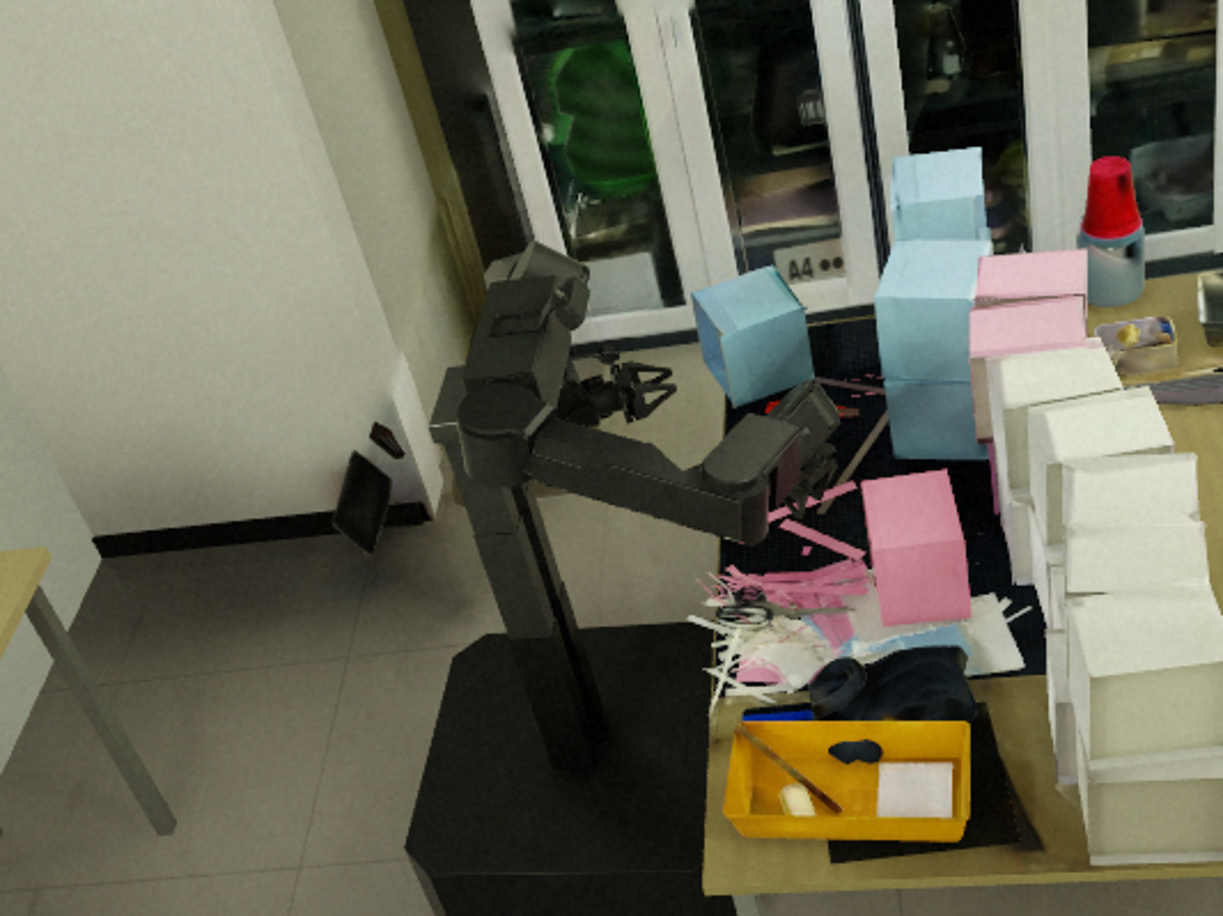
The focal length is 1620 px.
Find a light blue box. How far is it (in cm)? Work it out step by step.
Location: (733, 324)
Opposite edges: (735, 278), (775, 392)
Size in pixels = √((775 − 735)² + (392 − 278)²) = 121 px
Real size ≈ 21.5 cm
Depth = focal length × real size / size in pixels = 1620 × 21.5 / 121 = 287.9 cm
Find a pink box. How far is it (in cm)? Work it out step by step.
Location: (918, 538)
Opposite edges: (906, 475), (927, 621)
Size in pixels = √((927 − 906)² + (621 − 475)²) = 148 px
Real size ≈ 21.3 cm
Depth = focal length × real size / size in pixels = 1620 × 21.3 / 148 = 233.1 cm
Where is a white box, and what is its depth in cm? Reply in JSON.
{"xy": [1056, 368], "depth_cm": 222.1}
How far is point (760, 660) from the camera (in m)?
2.36
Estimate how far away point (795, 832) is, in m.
2.09
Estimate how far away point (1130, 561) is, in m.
1.91
